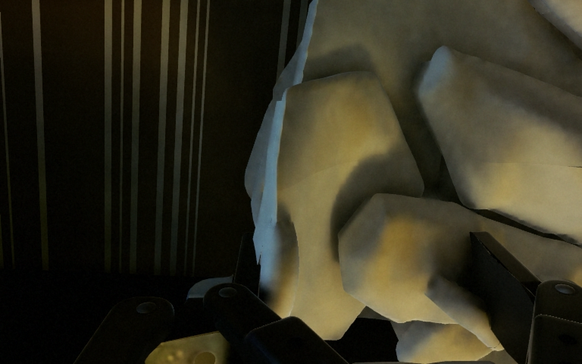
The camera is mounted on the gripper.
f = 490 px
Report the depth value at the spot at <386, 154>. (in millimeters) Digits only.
171
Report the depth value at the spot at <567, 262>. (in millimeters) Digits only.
172
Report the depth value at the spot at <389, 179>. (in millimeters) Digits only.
174
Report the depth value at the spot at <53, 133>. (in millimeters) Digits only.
259
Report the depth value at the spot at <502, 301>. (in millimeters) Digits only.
138
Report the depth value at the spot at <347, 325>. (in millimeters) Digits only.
185
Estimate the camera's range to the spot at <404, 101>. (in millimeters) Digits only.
188
